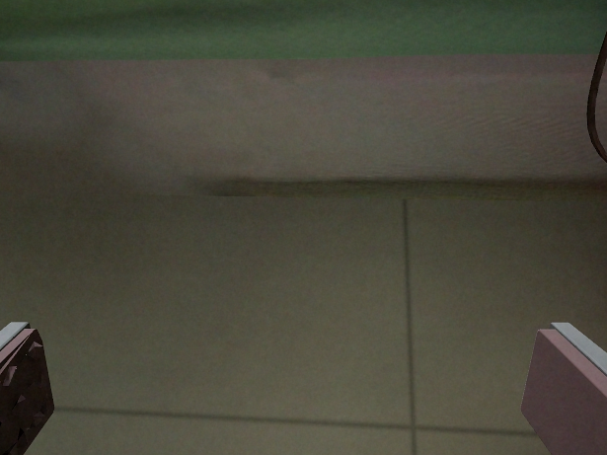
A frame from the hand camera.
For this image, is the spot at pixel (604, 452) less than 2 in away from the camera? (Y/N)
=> N.
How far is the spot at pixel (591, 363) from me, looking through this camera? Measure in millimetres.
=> About 76 mm.
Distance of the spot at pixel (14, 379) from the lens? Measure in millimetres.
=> About 76 mm.
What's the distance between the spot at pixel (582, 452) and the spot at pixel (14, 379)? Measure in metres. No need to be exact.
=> About 0.10 m.
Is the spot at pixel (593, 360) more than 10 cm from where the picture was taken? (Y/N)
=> N.
